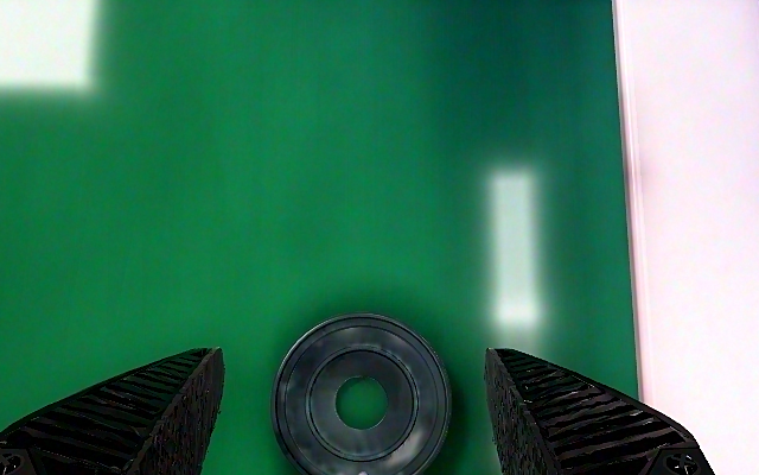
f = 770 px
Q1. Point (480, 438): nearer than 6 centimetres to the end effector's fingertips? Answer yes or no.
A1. yes

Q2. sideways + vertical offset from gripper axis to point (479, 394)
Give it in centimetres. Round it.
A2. Move the gripper 3 centimetres right and 2 centimetres down.

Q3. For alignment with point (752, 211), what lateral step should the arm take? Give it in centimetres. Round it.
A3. About 10 centimetres right, I think.

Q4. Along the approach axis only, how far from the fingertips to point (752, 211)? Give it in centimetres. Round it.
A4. It's 4 centimetres.

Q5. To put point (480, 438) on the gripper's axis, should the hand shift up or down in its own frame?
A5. It's down.

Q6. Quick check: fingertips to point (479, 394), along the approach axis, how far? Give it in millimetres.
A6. I'd say 12 millimetres.

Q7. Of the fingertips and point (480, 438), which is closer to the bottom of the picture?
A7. Point (480, 438) is closer to the bottom edge than the fingertips.

